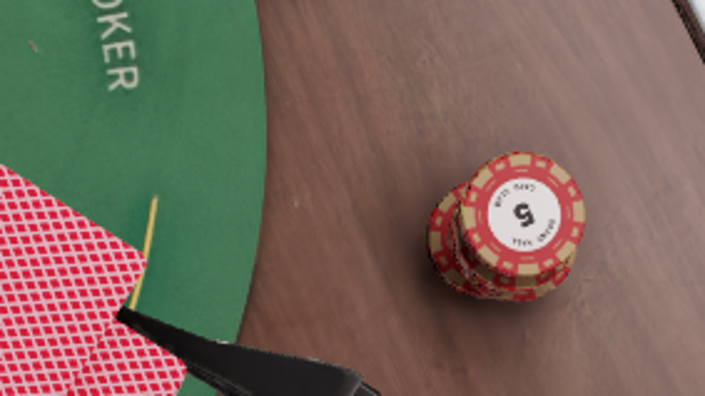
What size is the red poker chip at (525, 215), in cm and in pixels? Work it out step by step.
Actual span ~ 3.9 cm
Edges: (463, 215), (584, 215)
Apparent span = 584 - 463 = 121 px
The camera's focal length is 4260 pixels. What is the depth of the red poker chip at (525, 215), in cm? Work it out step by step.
Depth = focal length * actual span / apparent span = 4260 * 3.9 / 121 = 137.3 cm
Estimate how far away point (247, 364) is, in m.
1.21
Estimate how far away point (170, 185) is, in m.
1.44
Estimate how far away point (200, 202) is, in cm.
144.0
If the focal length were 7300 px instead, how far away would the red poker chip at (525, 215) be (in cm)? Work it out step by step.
Depth = focal length * actual span / apparent span = 7300 * 3.9 / 121 = 235.3 cm
